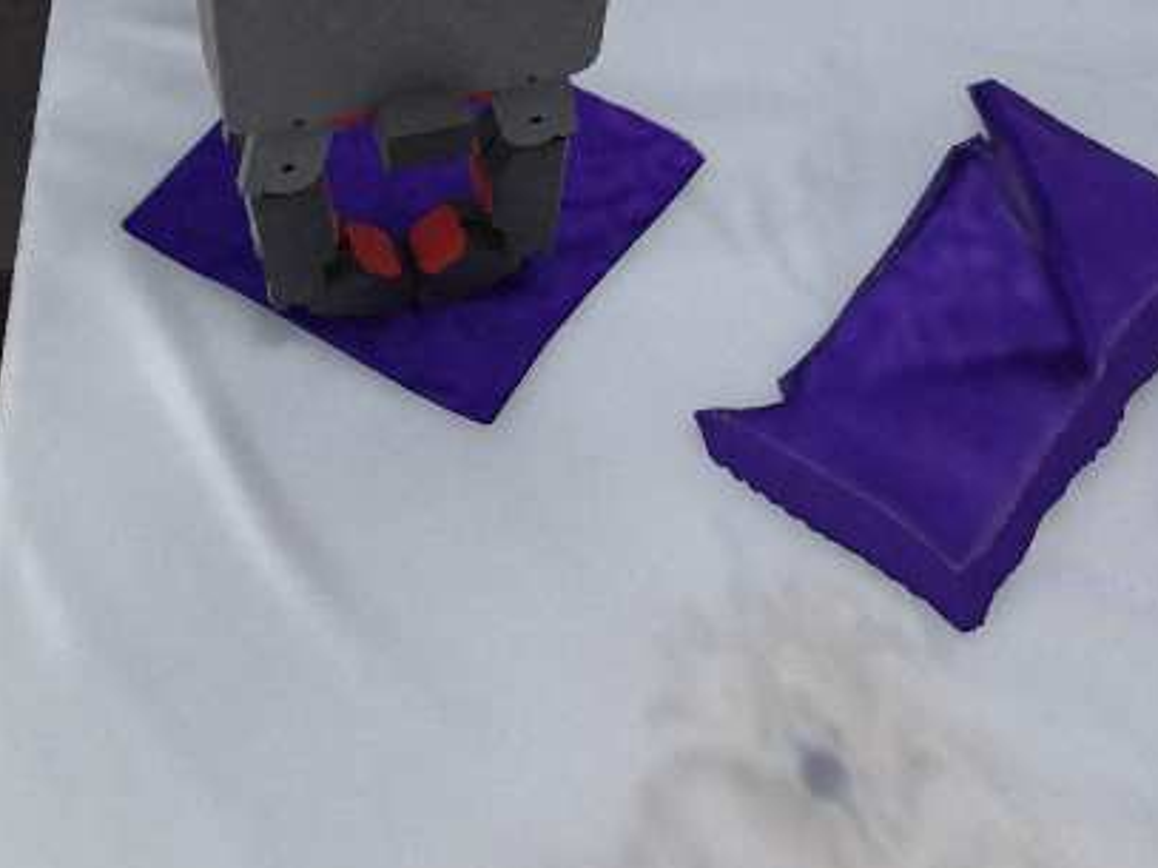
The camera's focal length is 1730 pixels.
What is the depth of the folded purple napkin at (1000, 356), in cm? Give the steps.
Actual size ≈ 15.6 cm
Endpoints: (875, 264), (1112, 438)
Apparent size = √((1112 - 875)² + (438 - 264)²) = 294 px
Distance = focal length × actual size / apparent size = 1730 × 15.6 / 294 = 91.8 cm
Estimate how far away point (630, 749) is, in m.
0.81
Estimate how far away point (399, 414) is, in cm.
90.1
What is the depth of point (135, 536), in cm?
85.2
